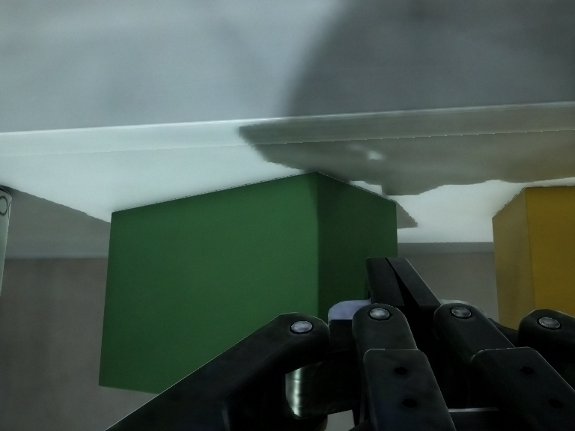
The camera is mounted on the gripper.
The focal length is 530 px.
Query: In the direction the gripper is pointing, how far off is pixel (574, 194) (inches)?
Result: 1.2 in
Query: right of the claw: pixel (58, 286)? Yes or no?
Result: No
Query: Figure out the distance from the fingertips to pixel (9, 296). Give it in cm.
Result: 39.6 cm
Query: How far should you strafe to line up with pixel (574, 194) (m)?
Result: 0.076 m right
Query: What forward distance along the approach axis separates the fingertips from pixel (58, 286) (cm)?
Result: 25.7 cm
